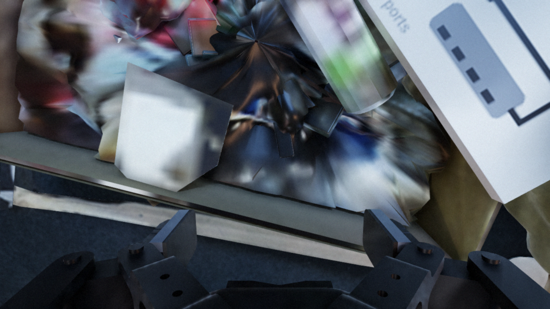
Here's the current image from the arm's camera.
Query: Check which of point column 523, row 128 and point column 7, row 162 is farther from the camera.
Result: point column 7, row 162
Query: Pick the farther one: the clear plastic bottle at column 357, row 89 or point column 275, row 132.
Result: point column 275, row 132
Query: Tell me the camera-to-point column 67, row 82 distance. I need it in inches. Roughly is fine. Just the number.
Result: 11
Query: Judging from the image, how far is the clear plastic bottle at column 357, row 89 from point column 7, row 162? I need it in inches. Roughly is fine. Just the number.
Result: 12
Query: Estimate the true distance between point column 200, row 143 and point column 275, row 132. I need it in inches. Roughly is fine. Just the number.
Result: 3
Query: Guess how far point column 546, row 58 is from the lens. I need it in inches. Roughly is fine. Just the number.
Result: 8
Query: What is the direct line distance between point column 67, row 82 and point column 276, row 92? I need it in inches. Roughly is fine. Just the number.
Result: 8
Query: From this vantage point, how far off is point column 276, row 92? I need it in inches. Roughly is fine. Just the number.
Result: 11
